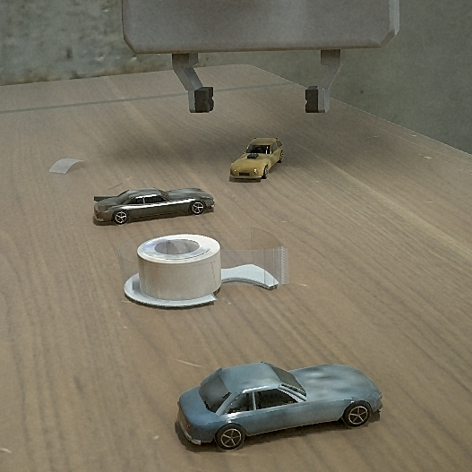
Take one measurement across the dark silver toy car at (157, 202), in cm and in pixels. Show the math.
Actual size ≈ 7.9 cm
Edge pixels: (94, 211), (212, 196)
Apparent size = √((212 - 94)² + (211 - 196)²) = 119 px
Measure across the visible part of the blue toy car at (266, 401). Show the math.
Actual size ≈ 7.3 cm
Edge pixels: (177, 417), (373, 382)
Apparent size = √((373 - 177)² + (417 - 382)²) = 199 px
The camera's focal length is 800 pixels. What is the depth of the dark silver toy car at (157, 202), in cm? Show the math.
Depth = focal length × actual size / apparent size = 800 × 7.9 / 119 = 53.1 cm
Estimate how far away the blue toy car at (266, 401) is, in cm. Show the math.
Depth = focal length × actual size / apparent size = 800 × 7.3 / 199 = 29.3 cm
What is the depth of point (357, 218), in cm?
50.1
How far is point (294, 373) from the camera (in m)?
0.298
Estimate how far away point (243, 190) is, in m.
0.575
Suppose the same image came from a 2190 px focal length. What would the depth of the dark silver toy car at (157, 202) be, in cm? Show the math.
Depth = focal length × actual size / apparent size = 2190 × 7.9 / 119 = 145.4 cm
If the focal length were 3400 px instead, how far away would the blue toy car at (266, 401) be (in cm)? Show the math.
Depth = focal length × actual size / apparent size = 3400 × 7.3 / 199 = 124.7 cm
